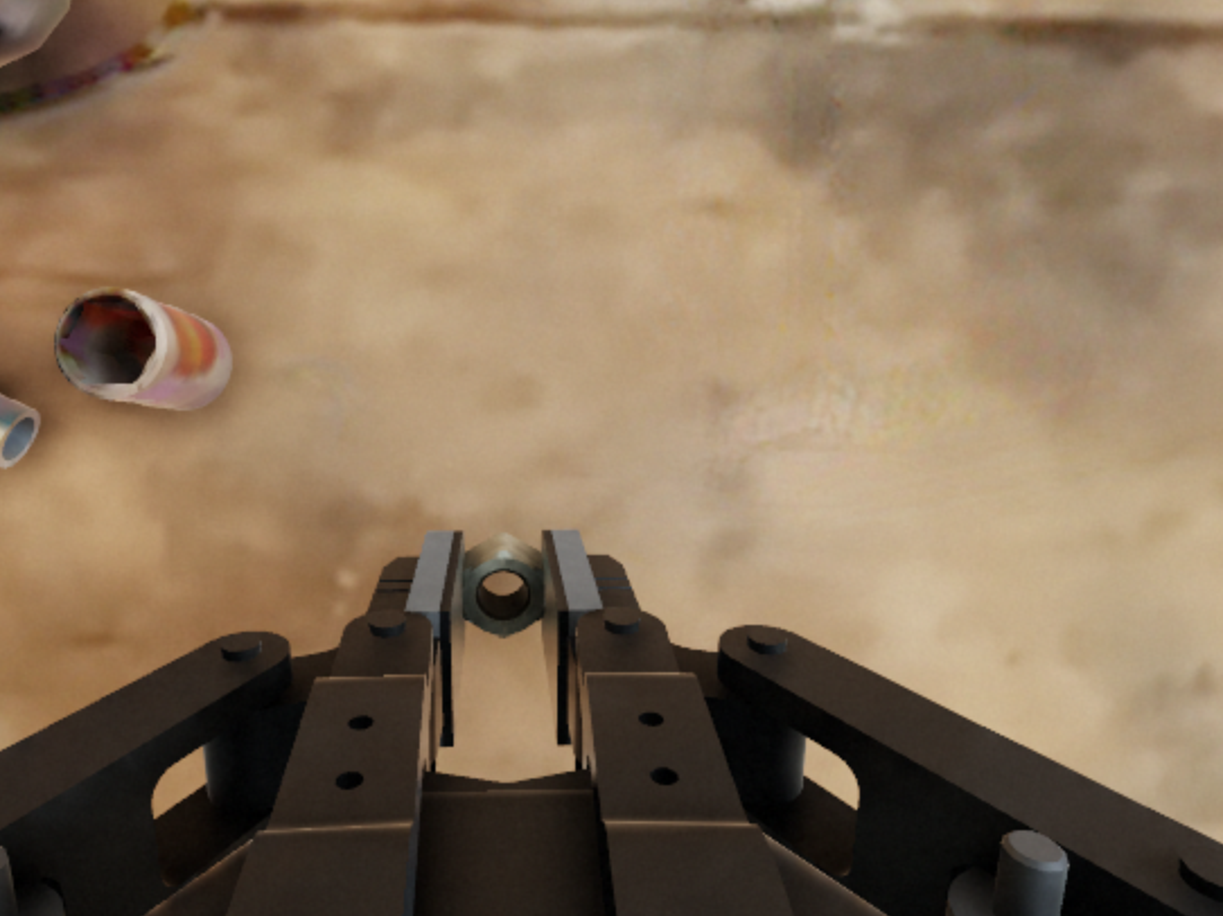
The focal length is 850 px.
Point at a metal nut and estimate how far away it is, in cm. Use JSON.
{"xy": [495, 551], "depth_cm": 14.9}
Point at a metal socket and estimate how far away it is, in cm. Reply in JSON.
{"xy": [188, 359], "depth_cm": 16.9}
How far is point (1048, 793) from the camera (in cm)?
8.0
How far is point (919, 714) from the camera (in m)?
0.09
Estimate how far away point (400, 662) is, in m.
0.11
